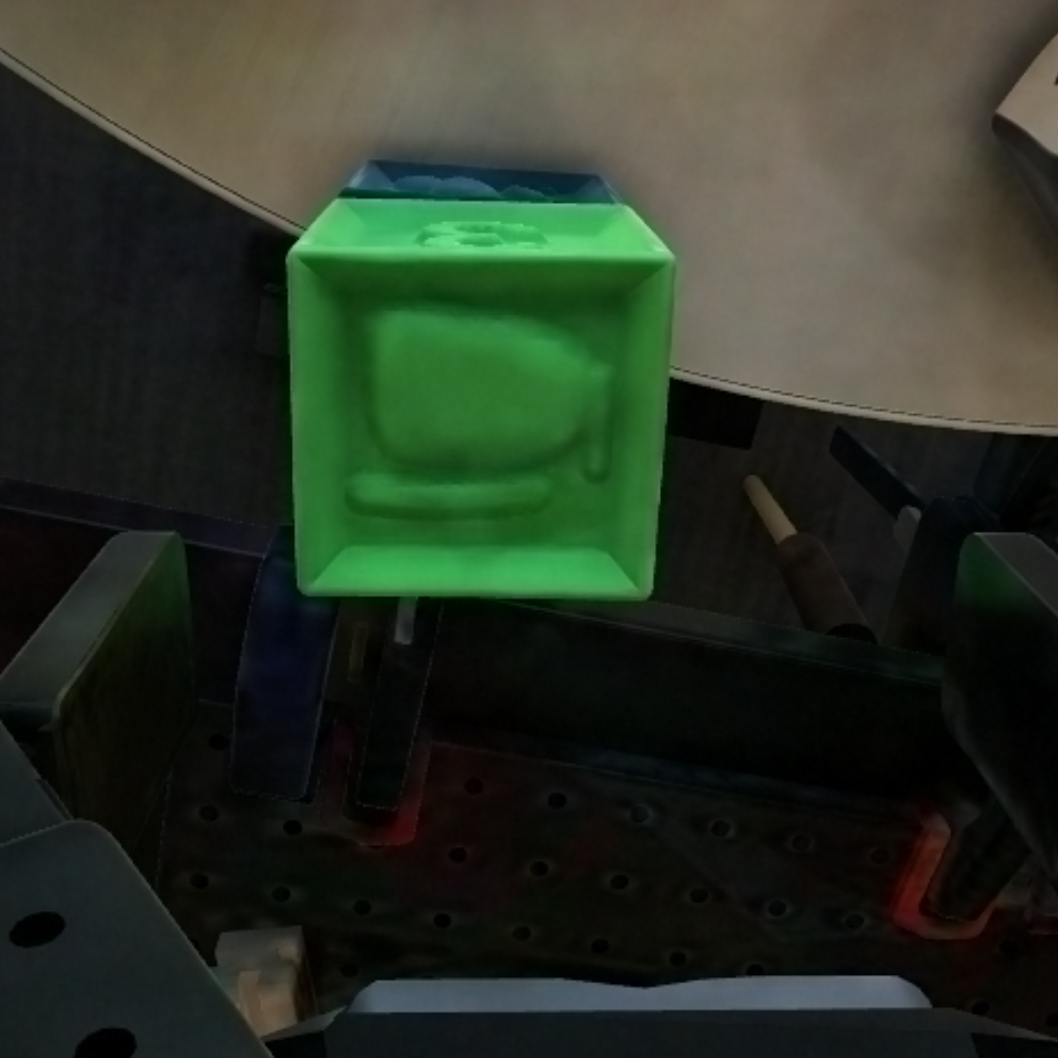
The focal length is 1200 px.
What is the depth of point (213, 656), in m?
0.36
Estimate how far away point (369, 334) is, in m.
0.17
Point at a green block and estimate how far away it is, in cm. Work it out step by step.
Pixel: (492, 428)
Edges: (290, 396), (666, 402)
Span in pixels = √((666 - 290)² + (402 - 396)²) = 376 px
Real span ≈ 5.4 cm
Depth = focal length · real span / span in pixels = 1200 · 5.4 / 376 = 17.2 cm
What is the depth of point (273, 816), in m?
0.36
